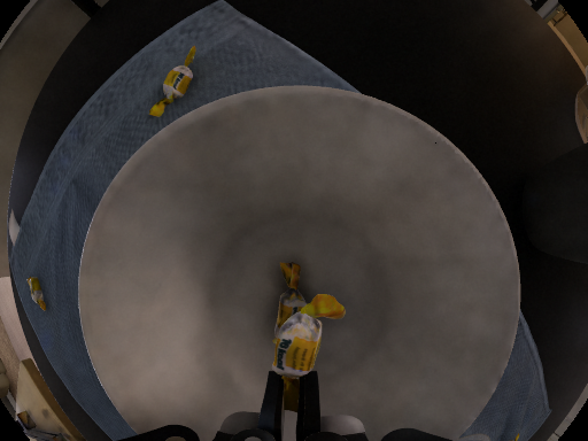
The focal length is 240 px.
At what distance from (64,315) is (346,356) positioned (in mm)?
244

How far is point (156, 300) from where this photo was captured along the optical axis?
0.311 ft

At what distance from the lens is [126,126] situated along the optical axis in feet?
0.455

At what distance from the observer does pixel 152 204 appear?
7.6 centimetres

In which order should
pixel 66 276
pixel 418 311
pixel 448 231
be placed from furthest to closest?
pixel 66 276
pixel 418 311
pixel 448 231

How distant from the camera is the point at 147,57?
145 millimetres

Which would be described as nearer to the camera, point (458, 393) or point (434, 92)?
point (458, 393)

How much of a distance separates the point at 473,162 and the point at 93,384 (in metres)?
0.372

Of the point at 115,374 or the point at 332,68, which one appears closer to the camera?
the point at 115,374

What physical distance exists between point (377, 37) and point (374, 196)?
0.483ft

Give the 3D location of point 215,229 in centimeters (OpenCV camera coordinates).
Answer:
(-3.9, 0.4, 11.3)

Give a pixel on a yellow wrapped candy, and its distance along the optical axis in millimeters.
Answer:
(300, 342), 74 millimeters

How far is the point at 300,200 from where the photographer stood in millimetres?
116

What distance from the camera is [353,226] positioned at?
0.390ft

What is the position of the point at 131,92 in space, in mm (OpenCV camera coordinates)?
(-133, -105, 142)

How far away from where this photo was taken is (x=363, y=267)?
122mm

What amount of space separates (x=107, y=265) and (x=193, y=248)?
0.153 ft

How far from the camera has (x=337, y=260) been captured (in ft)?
0.404
